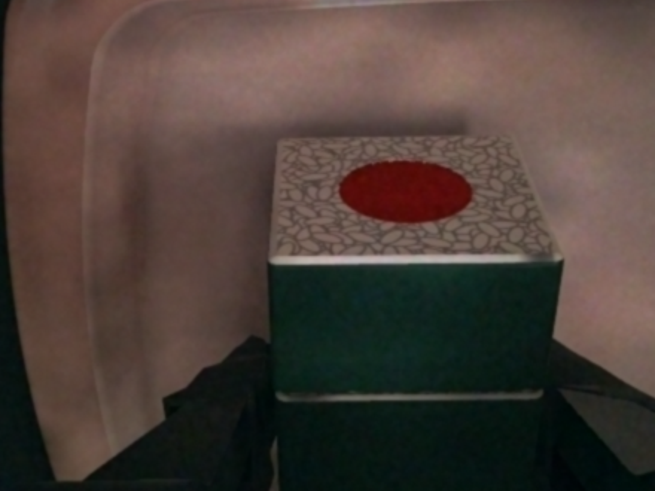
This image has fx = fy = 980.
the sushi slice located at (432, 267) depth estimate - 12.1 cm
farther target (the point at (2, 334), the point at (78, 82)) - the point at (2, 334)
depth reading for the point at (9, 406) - 19.7 cm
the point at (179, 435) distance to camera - 12.9 cm
